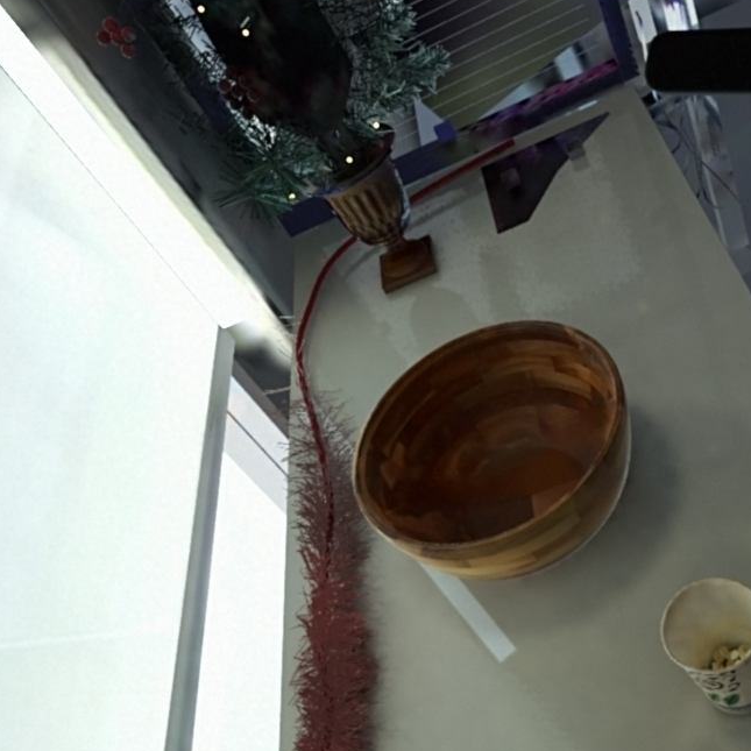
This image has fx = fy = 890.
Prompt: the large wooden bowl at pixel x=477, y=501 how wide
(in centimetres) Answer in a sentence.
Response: The real-world width of the large wooden bowl at pixel x=477, y=501 is close to 29.4 centimetres.

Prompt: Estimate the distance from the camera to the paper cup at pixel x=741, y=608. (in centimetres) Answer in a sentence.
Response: From where the picture was taken, the paper cup at pixel x=741, y=608 is about 76.3 centimetres away.

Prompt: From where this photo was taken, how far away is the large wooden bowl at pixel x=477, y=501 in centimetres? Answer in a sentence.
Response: From where the picture was taken, the large wooden bowl at pixel x=477, y=501 is about 103.8 centimetres away.

